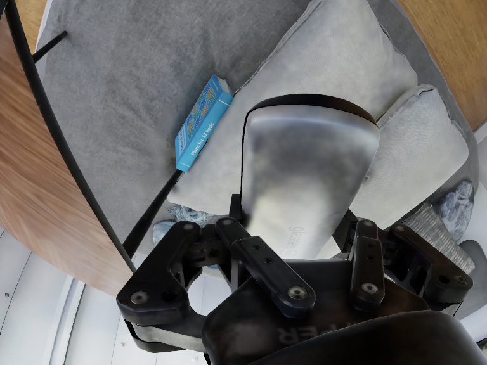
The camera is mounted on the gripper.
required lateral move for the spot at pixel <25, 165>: Left
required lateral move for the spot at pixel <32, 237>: Left
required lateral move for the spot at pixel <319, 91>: Right
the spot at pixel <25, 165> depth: 18.2 cm
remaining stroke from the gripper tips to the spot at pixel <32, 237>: 10.5 cm
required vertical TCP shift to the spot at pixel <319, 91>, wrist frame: Up 8.8 cm
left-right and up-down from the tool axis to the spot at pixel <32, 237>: Left 39.8 cm, then down 12.4 cm
